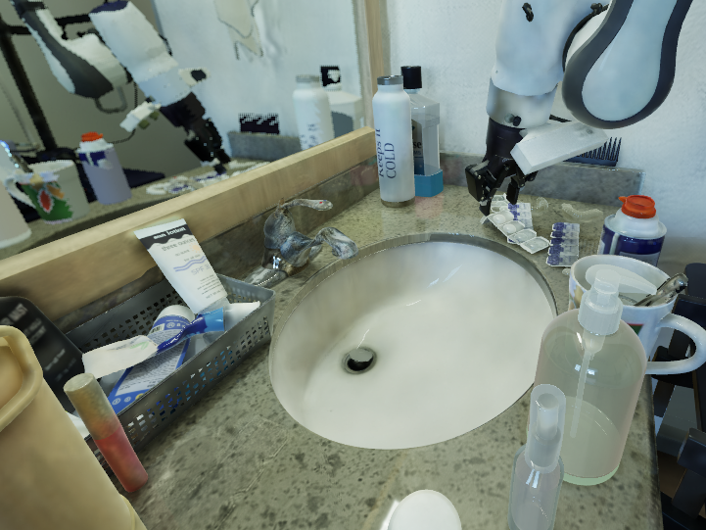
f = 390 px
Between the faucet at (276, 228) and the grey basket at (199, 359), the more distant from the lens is the faucet.
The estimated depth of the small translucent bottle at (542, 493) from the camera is 23.5 centimetres.
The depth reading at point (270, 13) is 58.1 centimetres.
